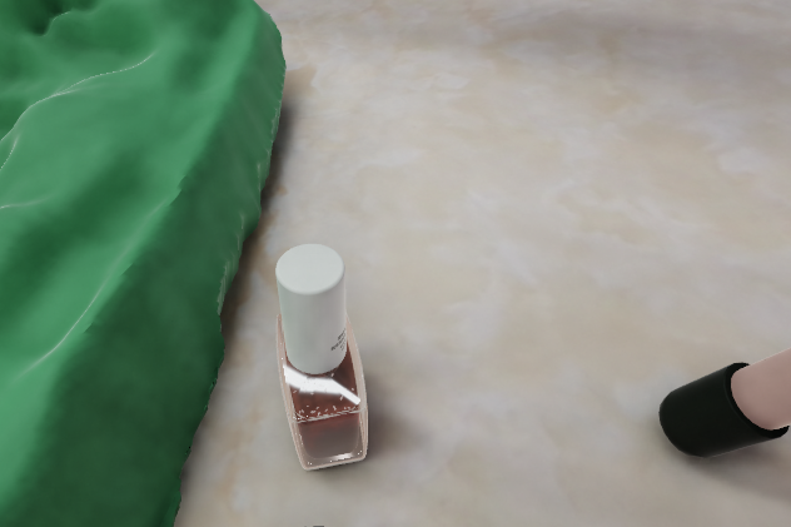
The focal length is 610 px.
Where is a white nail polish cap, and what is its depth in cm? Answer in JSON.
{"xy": [314, 314], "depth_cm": 13.5}
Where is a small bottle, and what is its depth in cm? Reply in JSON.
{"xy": [333, 428], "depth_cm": 15.0}
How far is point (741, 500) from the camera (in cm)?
16.1
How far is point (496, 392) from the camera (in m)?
0.184
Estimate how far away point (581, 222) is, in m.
0.232
